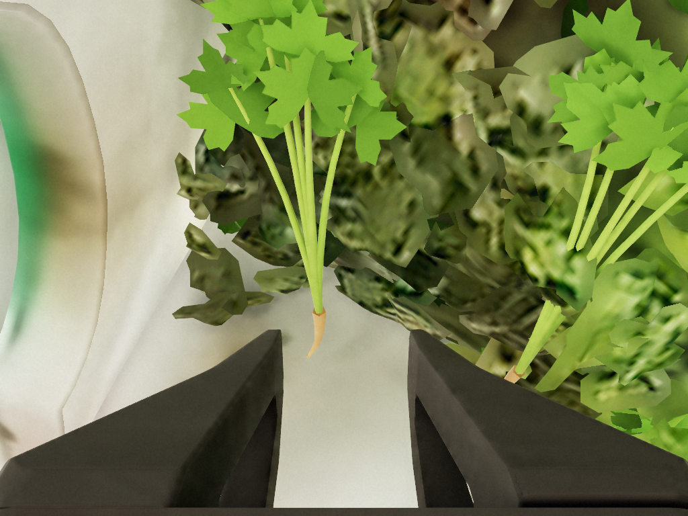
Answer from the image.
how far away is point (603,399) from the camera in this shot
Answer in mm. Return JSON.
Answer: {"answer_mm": 212}
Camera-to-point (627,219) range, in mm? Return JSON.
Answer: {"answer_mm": 166}
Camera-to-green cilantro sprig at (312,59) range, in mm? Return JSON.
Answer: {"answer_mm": 155}
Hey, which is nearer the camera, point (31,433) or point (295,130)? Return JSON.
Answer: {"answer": "point (295,130)"}
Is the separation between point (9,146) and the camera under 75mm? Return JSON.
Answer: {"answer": false}
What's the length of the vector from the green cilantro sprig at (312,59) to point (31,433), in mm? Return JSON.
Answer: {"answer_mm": 133}
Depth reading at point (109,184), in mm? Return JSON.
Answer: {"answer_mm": 183}
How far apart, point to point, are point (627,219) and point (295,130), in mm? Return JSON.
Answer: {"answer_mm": 80}
